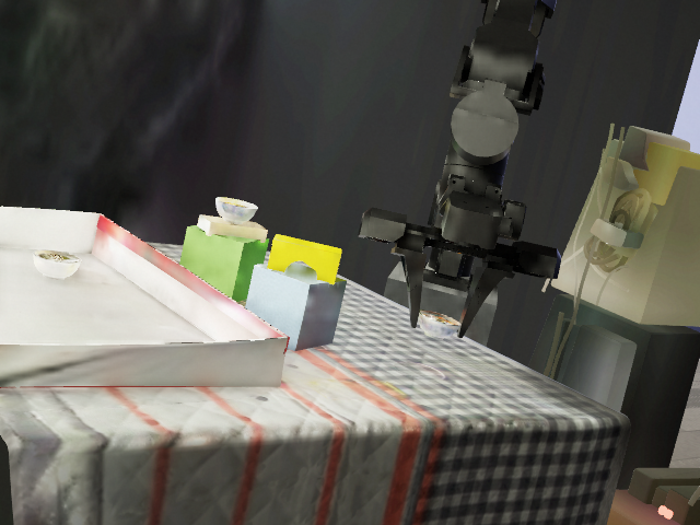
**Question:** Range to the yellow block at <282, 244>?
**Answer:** 859 mm.

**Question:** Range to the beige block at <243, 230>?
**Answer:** 968 mm.

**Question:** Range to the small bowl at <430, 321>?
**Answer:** 936 mm.

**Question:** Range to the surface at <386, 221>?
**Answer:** 923 mm.

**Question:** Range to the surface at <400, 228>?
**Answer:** 923 mm.

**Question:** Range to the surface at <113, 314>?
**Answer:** 819 mm.

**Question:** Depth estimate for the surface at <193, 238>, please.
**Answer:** 960 mm.

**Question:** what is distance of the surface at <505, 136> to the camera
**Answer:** 854 mm.

